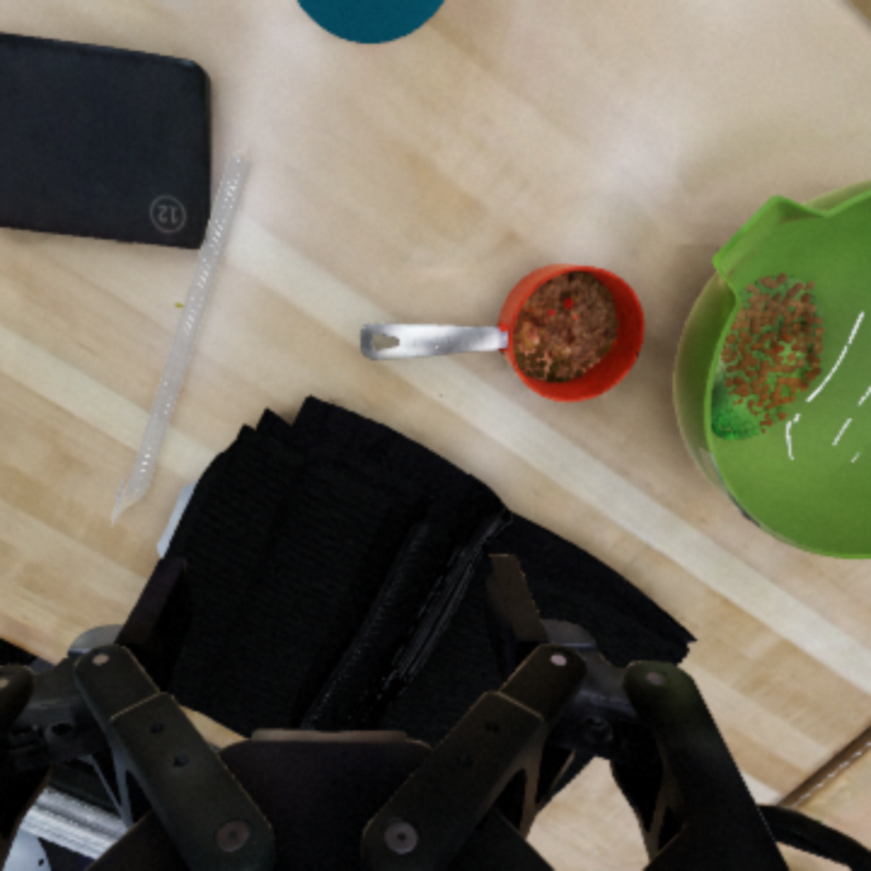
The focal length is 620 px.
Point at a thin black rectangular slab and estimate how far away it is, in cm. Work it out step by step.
Pixel: (139, 177)
Opposite edges: (74, 236), (96, 43)
Apparent size = sqrt((96 - 74)^2 + (236 - 43)^2) = 194 px
True size: about 9.4 cm
Depth = focal length * true size / apparent size = 620 * 9.4 / 194 = 30.0 cm
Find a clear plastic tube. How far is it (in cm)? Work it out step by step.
Pixel: (187, 335)
Opposite edges: (127, 507), (246, 146)
Apparent size = sqrt((246 - 127)^2 + (507 - 146)^2) = 380 px
True size: about 22.2 cm
Depth = focal length * true size / apparent size = 620 * 22.2 / 380 = 36.2 cm
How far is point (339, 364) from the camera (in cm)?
37.7
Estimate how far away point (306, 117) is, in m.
0.33
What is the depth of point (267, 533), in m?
0.38
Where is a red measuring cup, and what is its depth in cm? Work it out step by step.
Pixel: (427, 344)
Opposite edges: (360, 332), (643, 332)
Apparent size = 643 - 360 = 283 px
True size: about 15.5 cm
Depth = focal length * true size / apparent size = 620 * 15.5 / 283 = 34.0 cm
